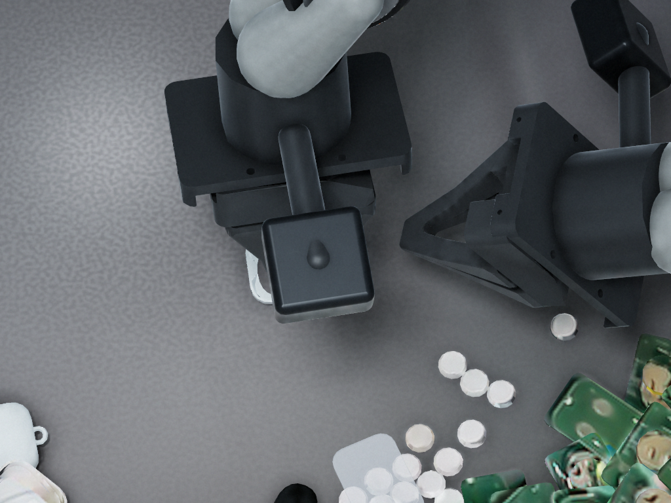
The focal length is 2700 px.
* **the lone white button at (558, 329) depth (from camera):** 128 centimetres
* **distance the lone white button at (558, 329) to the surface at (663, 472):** 9 centimetres
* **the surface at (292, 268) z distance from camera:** 112 centimetres
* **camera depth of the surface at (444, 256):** 122 centimetres
